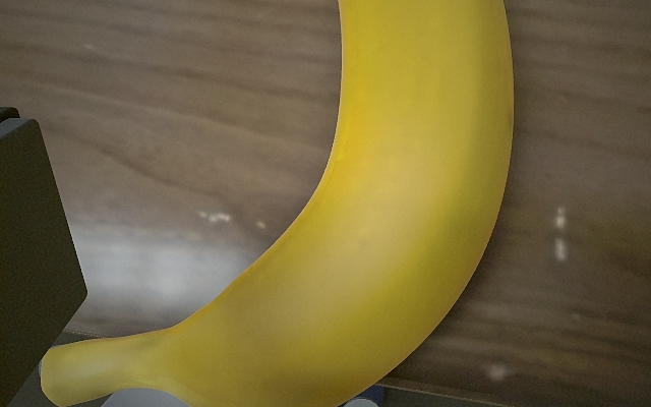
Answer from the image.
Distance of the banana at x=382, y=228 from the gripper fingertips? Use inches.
About 1.2 in

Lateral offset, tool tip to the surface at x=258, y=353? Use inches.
Left 0.7 in

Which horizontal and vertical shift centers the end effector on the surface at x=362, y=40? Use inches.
Left 0.0 in, then up 0.5 in

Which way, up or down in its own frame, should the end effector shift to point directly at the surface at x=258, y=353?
Down

